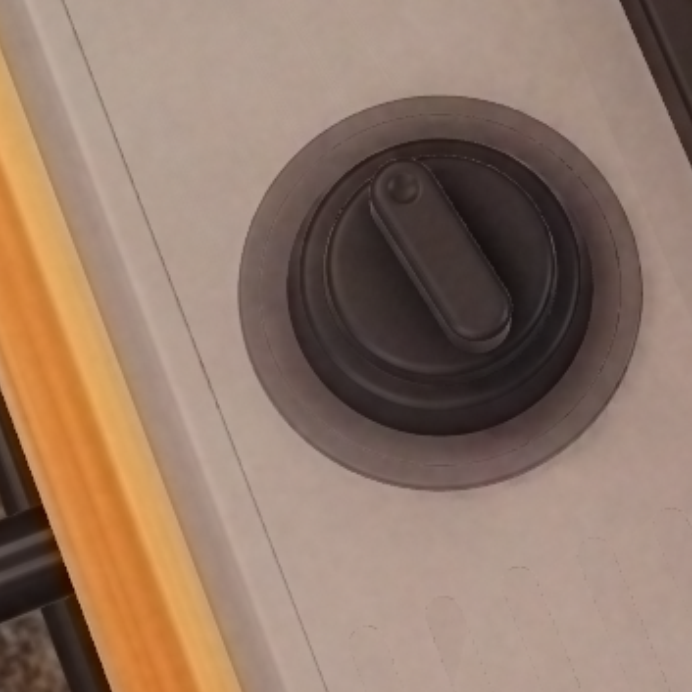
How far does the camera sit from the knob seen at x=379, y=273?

~32.6cm

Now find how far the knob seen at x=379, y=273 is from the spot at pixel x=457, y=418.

~1.9cm

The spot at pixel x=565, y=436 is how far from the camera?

~33.4cm

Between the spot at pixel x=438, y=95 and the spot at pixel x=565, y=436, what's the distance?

~4.5cm

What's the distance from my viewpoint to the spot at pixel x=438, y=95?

~34.6cm

